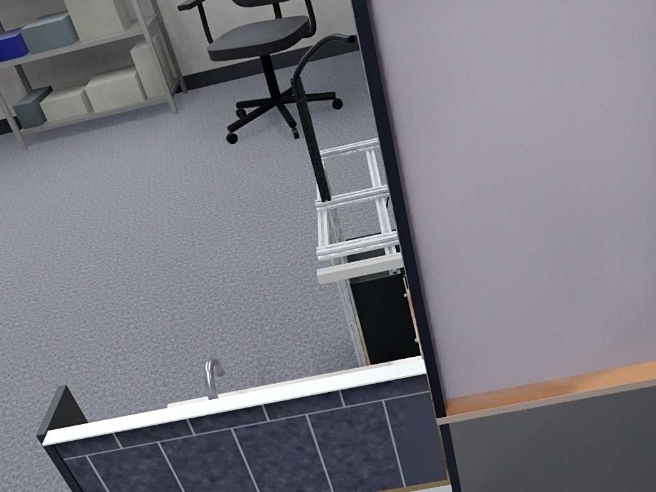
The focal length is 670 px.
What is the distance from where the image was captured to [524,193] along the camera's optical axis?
27.95 inches

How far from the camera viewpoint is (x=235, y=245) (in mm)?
2583

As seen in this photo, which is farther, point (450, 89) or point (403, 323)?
point (403, 323)

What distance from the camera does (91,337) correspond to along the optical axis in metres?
2.268

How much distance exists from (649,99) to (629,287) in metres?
0.228

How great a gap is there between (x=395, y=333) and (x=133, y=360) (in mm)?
907

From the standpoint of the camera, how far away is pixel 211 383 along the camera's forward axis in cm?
82.5

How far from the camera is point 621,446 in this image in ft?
2.866

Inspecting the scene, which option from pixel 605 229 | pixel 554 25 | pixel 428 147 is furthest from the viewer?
pixel 605 229

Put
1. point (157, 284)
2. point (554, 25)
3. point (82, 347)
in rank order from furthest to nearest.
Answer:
point (157, 284) → point (82, 347) → point (554, 25)

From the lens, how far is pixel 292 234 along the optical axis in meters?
2.554

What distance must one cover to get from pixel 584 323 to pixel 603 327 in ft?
0.083

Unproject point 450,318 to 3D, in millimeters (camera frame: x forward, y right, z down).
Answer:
(794, 145, 86)

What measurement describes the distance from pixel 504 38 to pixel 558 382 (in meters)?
0.442

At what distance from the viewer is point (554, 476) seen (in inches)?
35.47

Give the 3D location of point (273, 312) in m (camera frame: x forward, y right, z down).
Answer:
(2.152, -0.173, 0.212)

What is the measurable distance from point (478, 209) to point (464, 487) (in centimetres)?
41.2

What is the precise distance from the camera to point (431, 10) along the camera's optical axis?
0.610 metres

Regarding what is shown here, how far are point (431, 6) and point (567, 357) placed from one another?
465mm

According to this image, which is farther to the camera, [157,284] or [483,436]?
[157,284]

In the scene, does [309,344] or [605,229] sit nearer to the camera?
[605,229]

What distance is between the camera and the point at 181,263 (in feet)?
8.384

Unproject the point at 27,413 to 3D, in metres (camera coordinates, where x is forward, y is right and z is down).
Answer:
(2.000, -0.893, 0.499)
